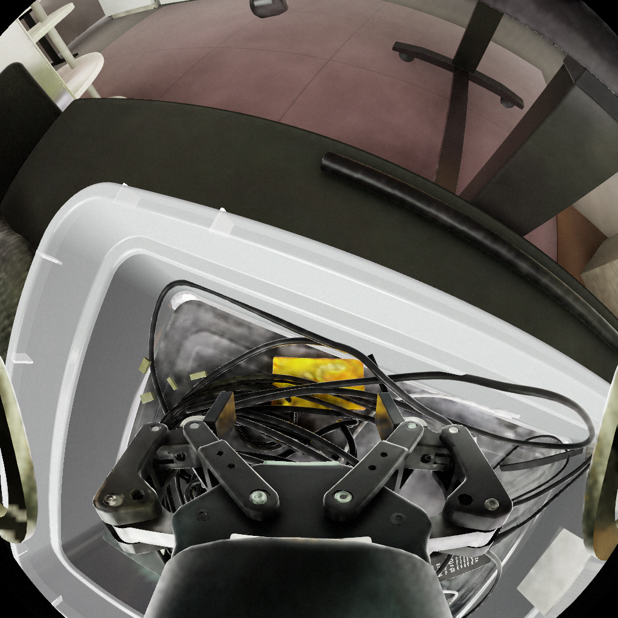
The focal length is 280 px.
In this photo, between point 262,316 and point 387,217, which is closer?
point 262,316

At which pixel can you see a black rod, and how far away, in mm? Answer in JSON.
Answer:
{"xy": [491, 245], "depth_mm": 259}

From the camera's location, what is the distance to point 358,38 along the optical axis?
0.96m

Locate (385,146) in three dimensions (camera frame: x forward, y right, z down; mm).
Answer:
(804, 252, -534)

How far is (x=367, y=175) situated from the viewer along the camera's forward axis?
10.58 inches

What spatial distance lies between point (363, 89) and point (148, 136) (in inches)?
36.73

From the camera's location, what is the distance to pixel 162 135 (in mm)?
312

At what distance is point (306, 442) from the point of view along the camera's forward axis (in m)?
0.20

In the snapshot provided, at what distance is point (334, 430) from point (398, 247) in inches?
7.35

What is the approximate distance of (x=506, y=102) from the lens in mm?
839

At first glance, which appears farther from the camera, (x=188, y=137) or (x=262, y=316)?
(x=188, y=137)

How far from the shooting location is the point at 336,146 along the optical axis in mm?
302

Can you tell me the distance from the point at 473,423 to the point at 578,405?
0.15m

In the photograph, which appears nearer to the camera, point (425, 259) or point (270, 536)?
point (270, 536)

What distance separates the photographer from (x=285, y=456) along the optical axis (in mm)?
195

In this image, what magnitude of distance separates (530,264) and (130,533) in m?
0.39

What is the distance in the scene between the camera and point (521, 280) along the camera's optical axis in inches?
10.76

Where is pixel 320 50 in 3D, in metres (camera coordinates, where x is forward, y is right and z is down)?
(0.925, 0.054, -1.192)

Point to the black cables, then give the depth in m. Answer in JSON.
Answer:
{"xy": [278, 427], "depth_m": 0.206}
